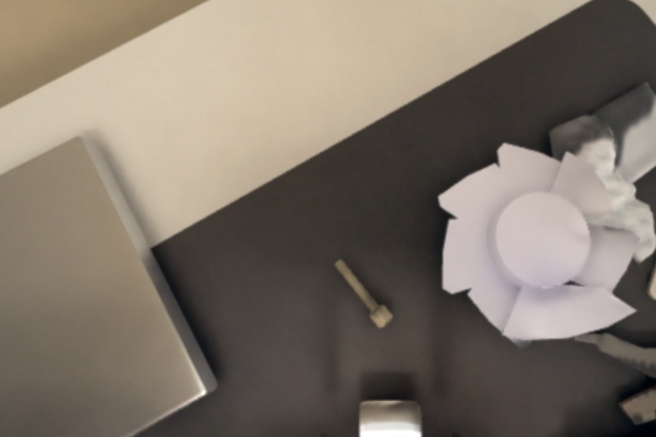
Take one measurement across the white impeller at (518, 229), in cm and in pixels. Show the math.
Actual size ≈ 8.9 cm
Edge pixels: (480, 169), (585, 332)
Apparent size = sqrt((585 - 480)^2 + (332 - 169)^2) = 194 px
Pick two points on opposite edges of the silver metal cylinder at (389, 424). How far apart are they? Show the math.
Actual size ≈ 2.8 cm
Edge pixels: (359, 424), (421, 424)
Apparent size = 421 - 359 = 62 px
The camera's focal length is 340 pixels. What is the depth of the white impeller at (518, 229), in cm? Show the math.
Distance from the camera = focal length * actual size / apparent size = 340 * 8.9 / 194 = 15.6 cm
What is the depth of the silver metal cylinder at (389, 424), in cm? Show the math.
Distance from the camera = focal length * actual size / apparent size = 340 * 2.8 / 62 = 15.4 cm
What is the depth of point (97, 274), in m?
0.167
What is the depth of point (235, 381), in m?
0.174
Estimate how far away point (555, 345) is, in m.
0.177
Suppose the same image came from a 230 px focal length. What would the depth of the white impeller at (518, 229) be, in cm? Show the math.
Distance from the camera = focal length * actual size / apparent size = 230 * 8.9 / 194 = 10.6 cm
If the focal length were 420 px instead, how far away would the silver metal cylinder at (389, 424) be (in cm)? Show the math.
Distance from the camera = focal length * actual size / apparent size = 420 * 2.8 / 62 = 19.0 cm
